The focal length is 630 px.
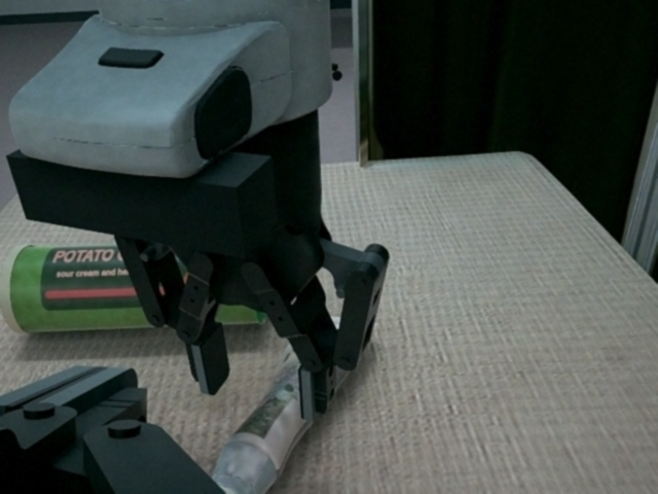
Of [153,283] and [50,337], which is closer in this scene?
[153,283]

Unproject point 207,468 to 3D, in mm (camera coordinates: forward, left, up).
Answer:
(372, 72, -131)

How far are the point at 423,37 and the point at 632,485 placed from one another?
50.2cm

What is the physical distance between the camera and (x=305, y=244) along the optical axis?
276 mm

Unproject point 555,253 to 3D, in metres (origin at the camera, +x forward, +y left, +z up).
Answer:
(0.562, -0.203, -0.006)

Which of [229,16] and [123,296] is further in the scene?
[123,296]

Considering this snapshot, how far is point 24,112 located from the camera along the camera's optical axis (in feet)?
0.637

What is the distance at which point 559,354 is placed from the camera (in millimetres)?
447

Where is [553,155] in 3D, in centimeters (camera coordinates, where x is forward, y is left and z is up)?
(78.7, -28.1, 11.4)

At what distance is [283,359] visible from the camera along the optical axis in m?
0.415

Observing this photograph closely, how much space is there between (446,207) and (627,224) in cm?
35.6

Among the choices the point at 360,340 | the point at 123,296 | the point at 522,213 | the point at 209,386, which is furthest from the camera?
the point at 522,213

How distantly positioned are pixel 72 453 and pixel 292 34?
163mm

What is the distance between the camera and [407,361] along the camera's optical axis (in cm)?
44.6

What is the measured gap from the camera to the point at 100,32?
220 millimetres

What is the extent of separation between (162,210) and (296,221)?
0.244 feet

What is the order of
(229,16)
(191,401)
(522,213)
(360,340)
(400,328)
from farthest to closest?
(522,213), (400,328), (191,401), (360,340), (229,16)

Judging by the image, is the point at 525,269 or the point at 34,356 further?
the point at 525,269

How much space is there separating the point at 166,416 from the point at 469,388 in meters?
0.201

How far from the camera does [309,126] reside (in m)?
0.256

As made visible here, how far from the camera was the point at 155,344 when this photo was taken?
472 mm

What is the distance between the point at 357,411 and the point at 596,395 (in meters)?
0.157

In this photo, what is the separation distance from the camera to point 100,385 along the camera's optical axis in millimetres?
132
